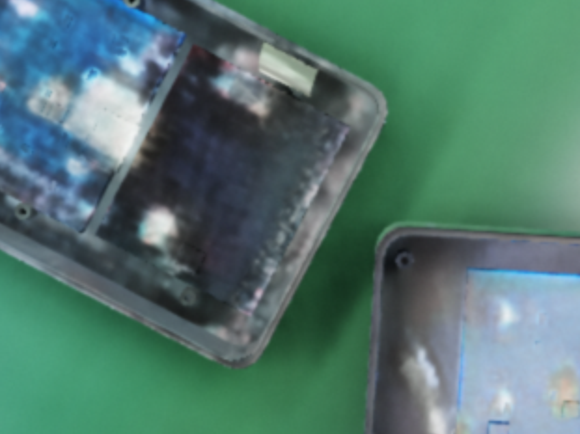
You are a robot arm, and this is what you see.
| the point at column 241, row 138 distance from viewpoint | 0.232 meters. |
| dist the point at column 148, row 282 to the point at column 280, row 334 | 0.036 meters. |
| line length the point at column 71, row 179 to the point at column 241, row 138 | 0.044 meters. |
